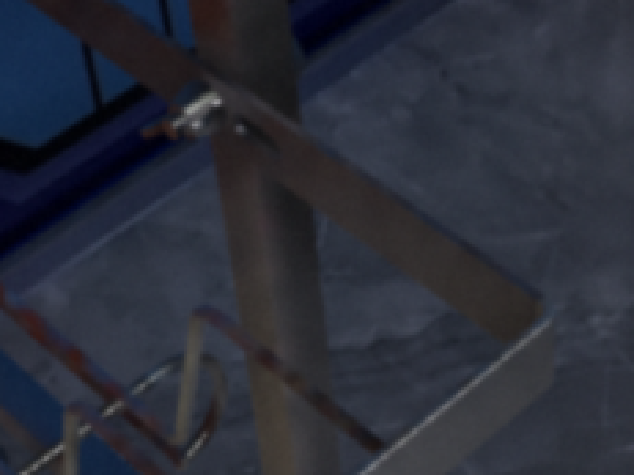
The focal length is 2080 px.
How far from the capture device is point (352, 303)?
0.74 meters

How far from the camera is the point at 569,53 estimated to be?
826mm

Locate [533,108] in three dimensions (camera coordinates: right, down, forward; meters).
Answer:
(0.083, -0.049, 0.804)

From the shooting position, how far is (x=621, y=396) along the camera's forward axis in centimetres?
69.9

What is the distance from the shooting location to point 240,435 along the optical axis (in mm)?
699

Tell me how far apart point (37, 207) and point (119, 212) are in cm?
3.7

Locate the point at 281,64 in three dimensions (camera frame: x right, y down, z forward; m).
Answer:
(-0.006, -0.027, 0.324)

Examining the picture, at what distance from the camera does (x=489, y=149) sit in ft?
2.59

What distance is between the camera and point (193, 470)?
690 mm

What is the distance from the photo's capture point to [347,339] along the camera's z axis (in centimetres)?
72.6

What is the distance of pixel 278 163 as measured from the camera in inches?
12.51

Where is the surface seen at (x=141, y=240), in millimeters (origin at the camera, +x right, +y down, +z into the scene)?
(-65, 1, 772)

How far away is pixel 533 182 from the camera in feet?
2.54
